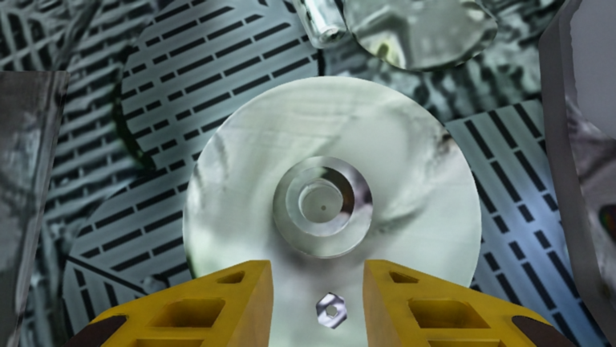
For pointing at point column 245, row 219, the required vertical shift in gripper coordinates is down.
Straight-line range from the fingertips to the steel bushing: 17.7 centimeters.
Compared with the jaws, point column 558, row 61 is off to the right.
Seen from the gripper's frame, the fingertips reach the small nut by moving 0.2 centimeters to the right, 5.5 centimeters down and 3.5 centimeters forward.
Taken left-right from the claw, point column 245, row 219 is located 3.2 centimeters to the left.
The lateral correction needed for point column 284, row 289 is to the left.
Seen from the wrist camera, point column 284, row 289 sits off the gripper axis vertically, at 5.4 centimeters down.
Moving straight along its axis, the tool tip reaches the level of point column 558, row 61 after 14.6 centimeters.
